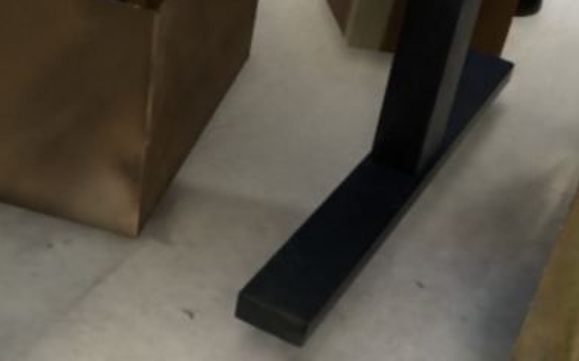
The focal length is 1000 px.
measured depth of the spot at x=396, y=145	996 millimeters.
measured depth of the cardboard box at x=92, y=145	896 millimeters.
measured depth of the spot at x=35, y=194	942 millimeters.
